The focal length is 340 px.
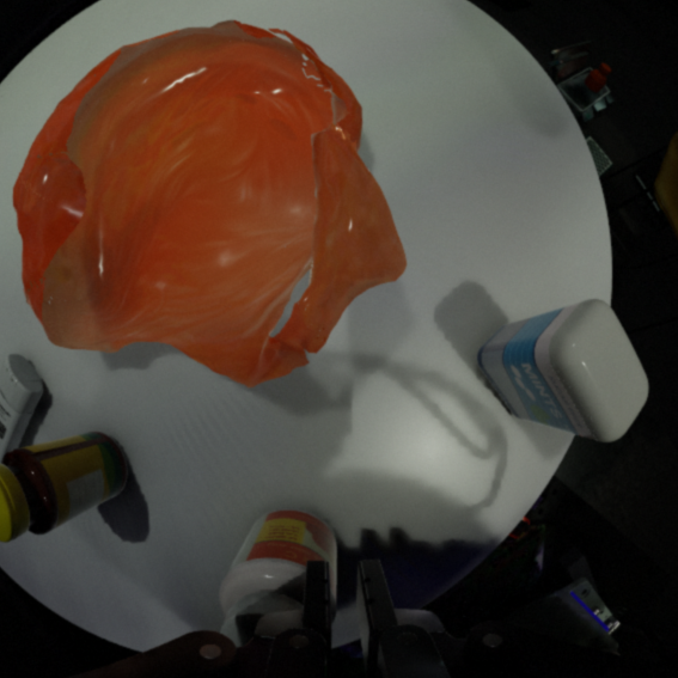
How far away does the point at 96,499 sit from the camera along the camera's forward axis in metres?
0.152

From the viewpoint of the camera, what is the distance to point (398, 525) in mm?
191

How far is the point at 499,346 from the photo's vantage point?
168 mm

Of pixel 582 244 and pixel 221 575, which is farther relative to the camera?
pixel 582 244

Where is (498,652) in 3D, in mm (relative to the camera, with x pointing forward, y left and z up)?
(42, -33, -63)

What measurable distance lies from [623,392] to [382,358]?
0.134m

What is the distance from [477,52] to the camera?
8.93 inches

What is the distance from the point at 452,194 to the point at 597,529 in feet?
1.341

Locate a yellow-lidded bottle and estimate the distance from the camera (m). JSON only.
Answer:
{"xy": [80, 462], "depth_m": 0.147}

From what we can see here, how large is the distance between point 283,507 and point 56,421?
0.192 m

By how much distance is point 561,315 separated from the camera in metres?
0.127

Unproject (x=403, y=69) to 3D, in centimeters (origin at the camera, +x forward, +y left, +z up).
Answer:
(22.2, -5.7, 23.0)

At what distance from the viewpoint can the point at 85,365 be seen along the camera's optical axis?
198 mm

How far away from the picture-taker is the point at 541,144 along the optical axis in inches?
8.54

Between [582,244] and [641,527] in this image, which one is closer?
[582,244]

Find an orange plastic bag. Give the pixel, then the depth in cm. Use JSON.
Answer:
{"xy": [287, 177], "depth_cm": 20.9}

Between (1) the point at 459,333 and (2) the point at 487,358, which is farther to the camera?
(1) the point at 459,333

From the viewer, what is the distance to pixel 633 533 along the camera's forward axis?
0.940 feet

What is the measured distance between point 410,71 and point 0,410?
0.436 m
